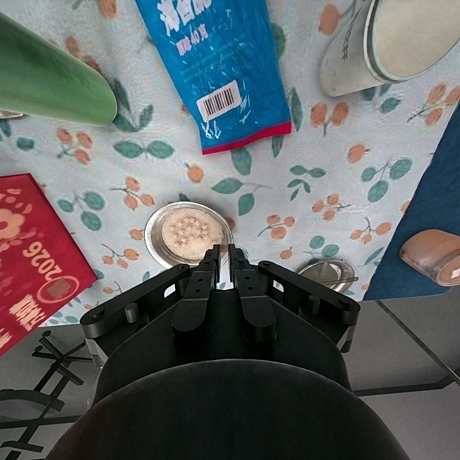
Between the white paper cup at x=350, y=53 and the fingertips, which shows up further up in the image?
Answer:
In the image, the white paper cup at x=350, y=53 appears further up.
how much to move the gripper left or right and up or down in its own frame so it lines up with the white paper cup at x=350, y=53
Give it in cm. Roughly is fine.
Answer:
Move the gripper 11 cm to the right and 18 cm up.
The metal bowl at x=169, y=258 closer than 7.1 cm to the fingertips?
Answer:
nope
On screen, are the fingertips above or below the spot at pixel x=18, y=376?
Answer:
The fingertips appear above the spot at pixel x=18, y=376 in the picture.
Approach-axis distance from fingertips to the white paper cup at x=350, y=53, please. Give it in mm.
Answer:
18 mm more.
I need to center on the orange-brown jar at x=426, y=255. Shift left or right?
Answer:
Right, that's it.
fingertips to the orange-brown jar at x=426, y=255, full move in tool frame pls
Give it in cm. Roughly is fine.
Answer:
Measured from the fingertips in the gripper frame, the orange-brown jar at x=426, y=255 lies 36 cm to the right, 5 cm down and 9 cm forward.
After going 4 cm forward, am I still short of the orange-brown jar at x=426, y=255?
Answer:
yep
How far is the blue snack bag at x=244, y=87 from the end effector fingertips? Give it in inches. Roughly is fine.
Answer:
About 7 in.
